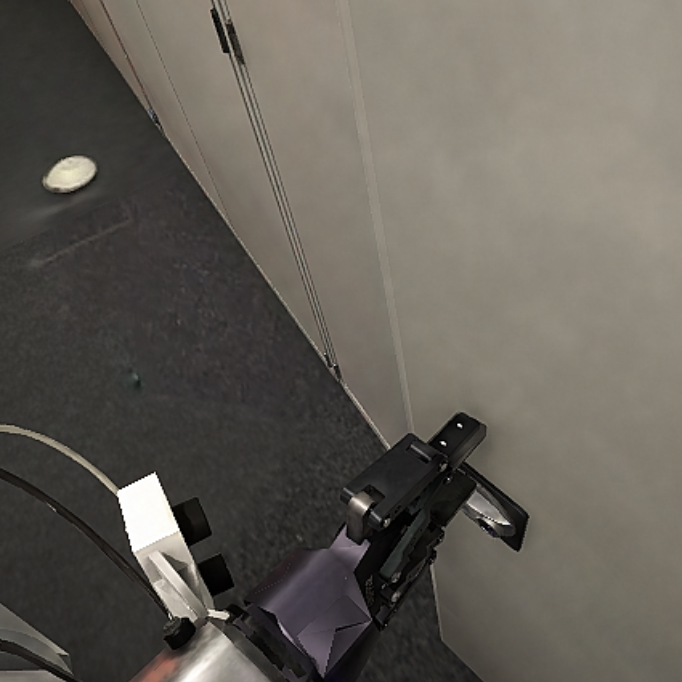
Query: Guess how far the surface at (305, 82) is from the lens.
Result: 0.733 m.
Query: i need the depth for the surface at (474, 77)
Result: 0.195 m.
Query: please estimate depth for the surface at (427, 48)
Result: 0.203 m.
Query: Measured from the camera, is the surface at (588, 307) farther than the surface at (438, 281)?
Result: No.
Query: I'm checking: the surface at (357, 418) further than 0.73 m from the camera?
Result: Yes.
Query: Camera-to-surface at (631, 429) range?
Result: 0.262 m.
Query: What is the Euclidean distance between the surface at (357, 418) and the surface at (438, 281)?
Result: 1.381 m.
